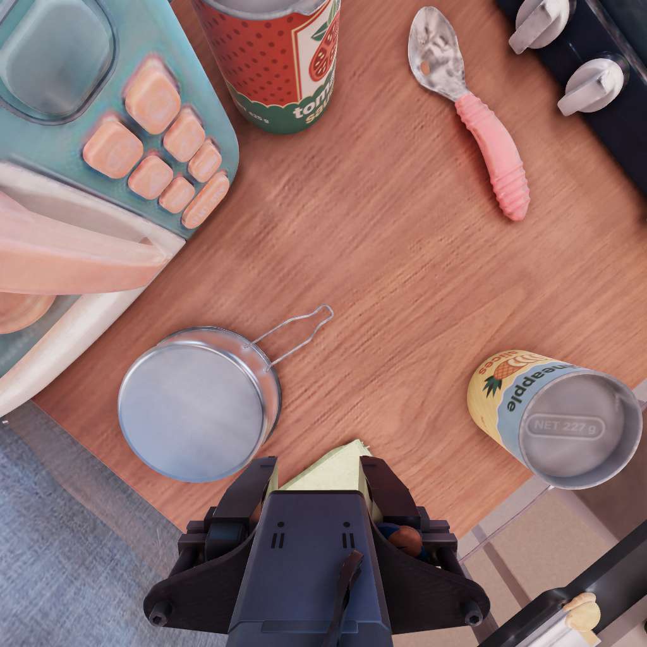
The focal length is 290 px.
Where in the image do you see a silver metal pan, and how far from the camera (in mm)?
(195, 429), 172 mm

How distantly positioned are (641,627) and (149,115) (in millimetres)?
456

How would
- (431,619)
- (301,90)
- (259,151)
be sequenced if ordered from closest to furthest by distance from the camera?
(431,619) < (301,90) < (259,151)

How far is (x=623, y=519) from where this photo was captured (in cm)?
44.8

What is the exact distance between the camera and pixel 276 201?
0.622 feet

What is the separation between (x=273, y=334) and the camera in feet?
0.655

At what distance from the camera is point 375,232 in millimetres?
194

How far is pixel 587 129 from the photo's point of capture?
19.0 centimetres

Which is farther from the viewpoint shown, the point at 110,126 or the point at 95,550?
the point at 95,550

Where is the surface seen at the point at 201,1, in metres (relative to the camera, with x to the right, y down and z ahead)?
(-0.044, -0.117, 0.106)

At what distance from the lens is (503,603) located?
3.461 feet

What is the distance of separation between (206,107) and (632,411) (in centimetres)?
25.6

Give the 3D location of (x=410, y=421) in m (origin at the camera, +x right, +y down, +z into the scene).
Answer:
(0.062, 0.071, 0.209)

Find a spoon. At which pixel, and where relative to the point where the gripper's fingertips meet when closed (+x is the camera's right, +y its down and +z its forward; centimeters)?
[429, 40], offset (6.8, -25.1, 2.9)

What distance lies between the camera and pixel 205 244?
0.192 meters

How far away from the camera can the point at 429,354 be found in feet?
0.669

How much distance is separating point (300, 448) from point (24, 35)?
0.710ft

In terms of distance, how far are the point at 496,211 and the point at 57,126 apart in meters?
0.222

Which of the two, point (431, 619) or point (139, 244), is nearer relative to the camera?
point (431, 619)
